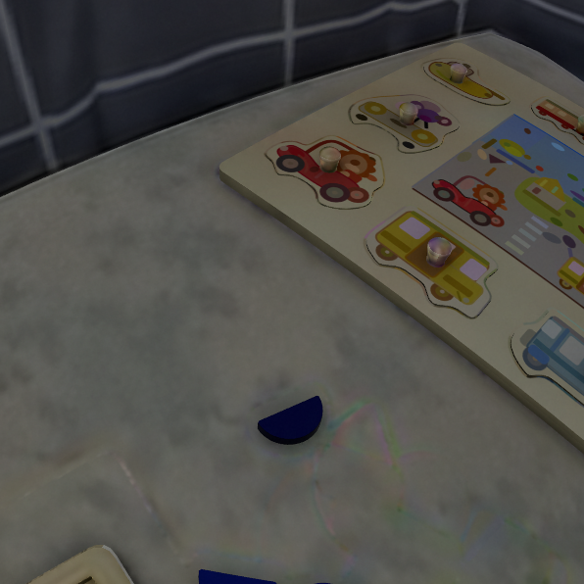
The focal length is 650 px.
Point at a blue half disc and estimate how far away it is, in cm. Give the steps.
Position in the image: (284, 423)
Opposite edges: (266, 437), (322, 413)
Span in pixels = sqrt((322 - 266)^2 + (437 - 413)^2) = 61 px
Actual span ≈ 2.2 cm
Distance = focal length * actual span / span in pixels = 650 * 2.2 / 61 = 23.4 cm
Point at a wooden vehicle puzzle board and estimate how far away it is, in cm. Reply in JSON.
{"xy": [515, 212], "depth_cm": 28.6}
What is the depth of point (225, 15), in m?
0.307
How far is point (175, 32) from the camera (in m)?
0.304
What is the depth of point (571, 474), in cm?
21.7
